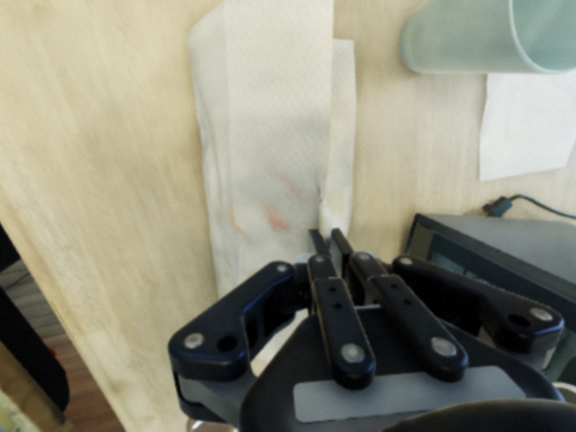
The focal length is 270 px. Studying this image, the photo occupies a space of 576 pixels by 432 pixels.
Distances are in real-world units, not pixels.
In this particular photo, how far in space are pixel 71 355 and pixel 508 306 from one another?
175.9cm

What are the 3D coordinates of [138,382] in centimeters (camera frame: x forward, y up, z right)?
(32.9, -20.2, -18.0)

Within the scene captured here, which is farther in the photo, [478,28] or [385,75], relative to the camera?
[385,75]

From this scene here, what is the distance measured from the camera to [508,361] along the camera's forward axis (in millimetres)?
72

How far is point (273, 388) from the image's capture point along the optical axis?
6.7 centimetres

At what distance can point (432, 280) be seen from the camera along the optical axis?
10.9 centimetres

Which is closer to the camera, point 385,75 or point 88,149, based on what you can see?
point 88,149

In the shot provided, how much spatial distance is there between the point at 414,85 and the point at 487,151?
12.8 cm

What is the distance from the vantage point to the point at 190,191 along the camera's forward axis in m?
0.263

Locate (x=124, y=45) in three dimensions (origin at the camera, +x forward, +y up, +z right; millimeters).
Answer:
(215, 135, -128)

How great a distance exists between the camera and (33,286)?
1158 millimetres

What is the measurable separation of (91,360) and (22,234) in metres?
0.158

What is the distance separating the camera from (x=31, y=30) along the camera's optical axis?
0.202 meters

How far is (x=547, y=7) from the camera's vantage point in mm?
181

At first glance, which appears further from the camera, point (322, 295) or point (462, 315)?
point (462, 315)

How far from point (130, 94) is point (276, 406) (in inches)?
10.02

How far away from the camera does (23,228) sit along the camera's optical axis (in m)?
0.247
